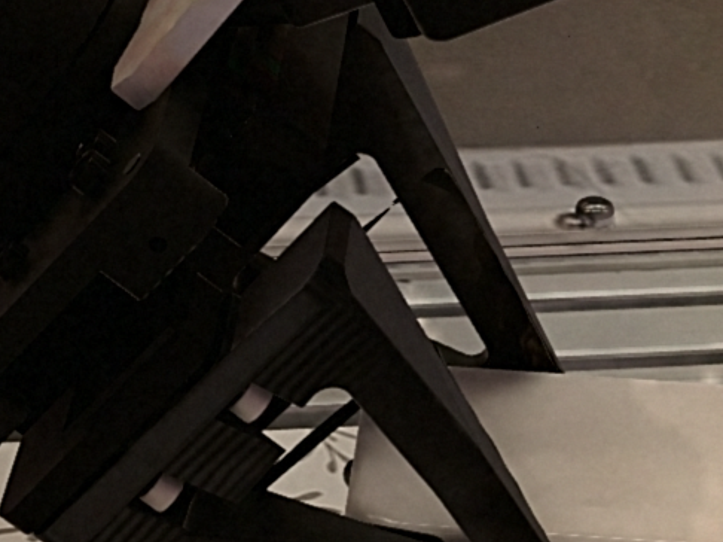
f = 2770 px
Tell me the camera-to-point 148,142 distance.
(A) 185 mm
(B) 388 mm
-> B
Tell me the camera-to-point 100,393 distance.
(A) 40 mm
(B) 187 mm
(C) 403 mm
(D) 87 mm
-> C
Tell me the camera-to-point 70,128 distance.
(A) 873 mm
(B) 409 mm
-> B
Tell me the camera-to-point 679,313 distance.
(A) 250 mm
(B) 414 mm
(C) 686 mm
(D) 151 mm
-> C
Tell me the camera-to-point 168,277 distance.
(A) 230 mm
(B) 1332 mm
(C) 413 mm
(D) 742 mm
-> C
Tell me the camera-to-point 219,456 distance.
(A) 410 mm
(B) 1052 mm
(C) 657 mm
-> A
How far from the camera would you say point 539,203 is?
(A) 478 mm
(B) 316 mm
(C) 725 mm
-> C
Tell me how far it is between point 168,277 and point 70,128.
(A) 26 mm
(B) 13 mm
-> A
